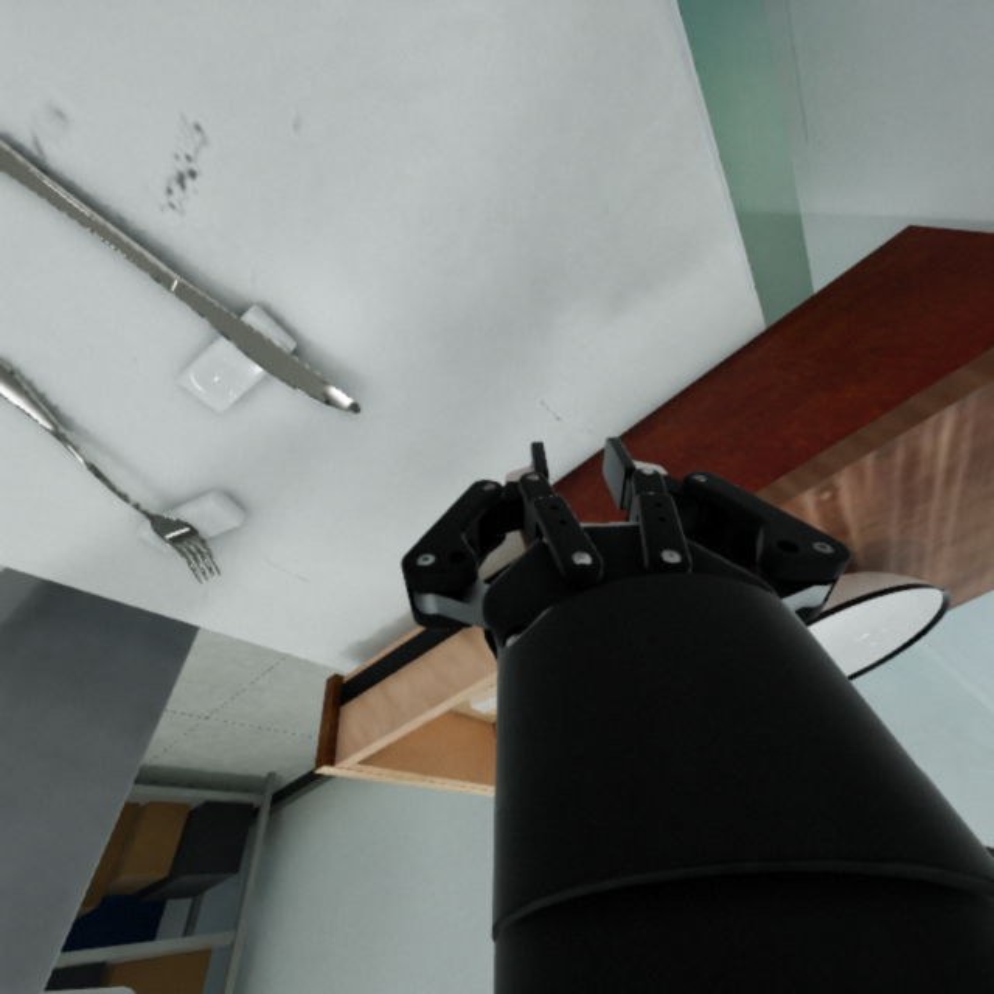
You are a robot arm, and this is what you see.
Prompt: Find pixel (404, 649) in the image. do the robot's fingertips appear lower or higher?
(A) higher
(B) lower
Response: A

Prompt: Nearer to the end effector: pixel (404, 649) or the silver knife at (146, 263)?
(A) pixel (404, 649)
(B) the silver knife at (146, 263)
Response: B

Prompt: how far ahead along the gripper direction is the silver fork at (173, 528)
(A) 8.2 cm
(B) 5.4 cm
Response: B

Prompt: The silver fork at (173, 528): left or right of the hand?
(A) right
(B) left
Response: B

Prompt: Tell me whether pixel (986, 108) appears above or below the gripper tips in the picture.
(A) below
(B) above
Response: B

